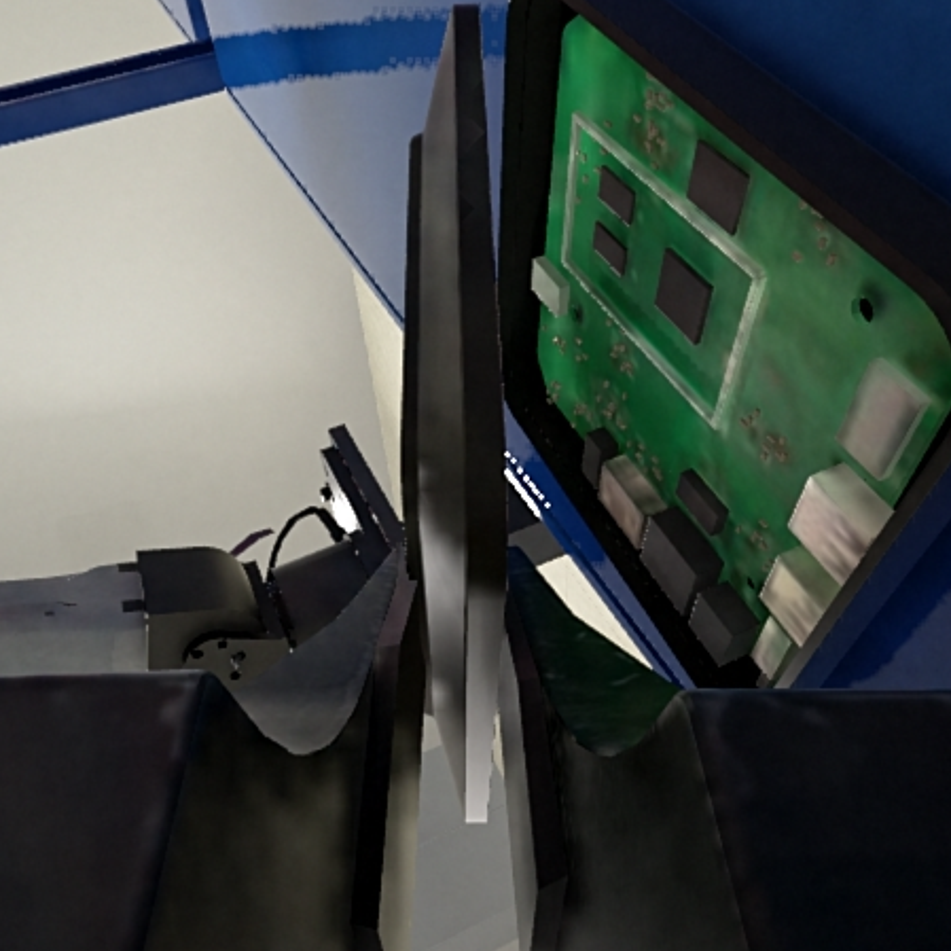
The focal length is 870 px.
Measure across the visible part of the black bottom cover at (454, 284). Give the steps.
Physical span: about 12.7 cm
Endpoints: (454, 4), (454, 787)
Span in pixels = 787 - 4 = 783 px
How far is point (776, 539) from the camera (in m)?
0.155
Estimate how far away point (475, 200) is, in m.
0.110
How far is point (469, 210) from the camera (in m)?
0.109
